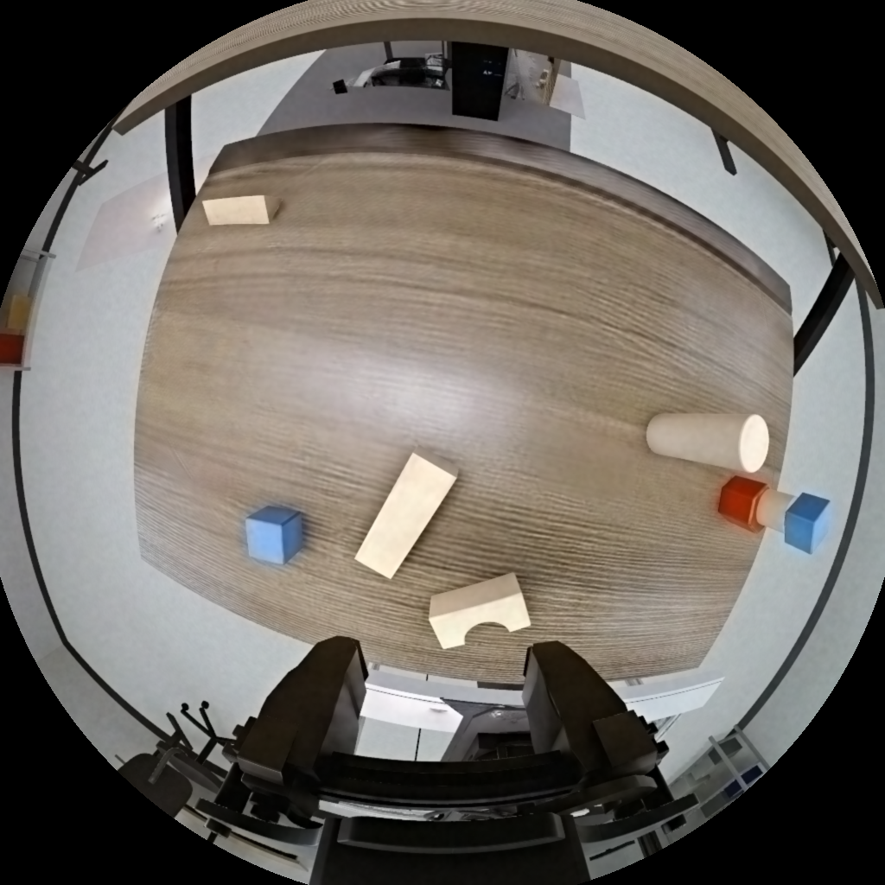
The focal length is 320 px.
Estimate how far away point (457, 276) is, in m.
0.19
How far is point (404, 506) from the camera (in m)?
0.19
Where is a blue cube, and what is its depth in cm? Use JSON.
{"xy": [795, 516], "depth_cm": 11.4}
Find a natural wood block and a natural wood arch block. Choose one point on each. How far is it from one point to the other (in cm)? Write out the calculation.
Natural wood block: at (388, 546), depth ~ 19.7 cm
Natural wood arch block: at (500, 590), depth ~ 18.6 cm
Offset across the image ~ 7.7 cm
Depth offset = 19.7 - 18.6 = 1.1 cm
Total distance = sqrt(offset across the image**2 + depth offset**2) = sqrt(7.7**2 + 1.1**2) = 7.8 cm
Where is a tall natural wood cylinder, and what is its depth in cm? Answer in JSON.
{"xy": [740, 449], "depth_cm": 10.4}
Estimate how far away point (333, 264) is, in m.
0.19
